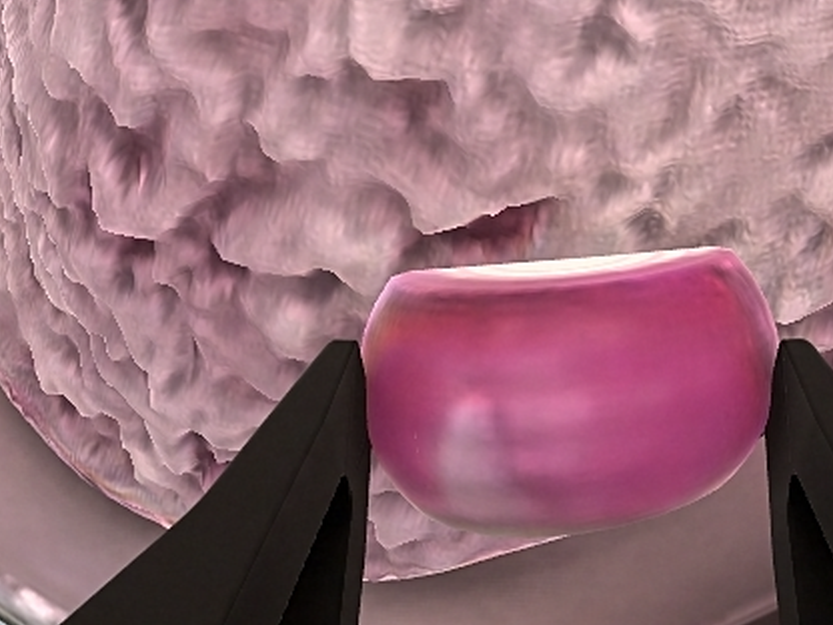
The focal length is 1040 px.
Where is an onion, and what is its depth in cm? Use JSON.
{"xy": [575, 355], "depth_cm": 10.3}
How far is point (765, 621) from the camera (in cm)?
15.6
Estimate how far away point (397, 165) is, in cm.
14.5
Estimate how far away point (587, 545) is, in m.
0.194
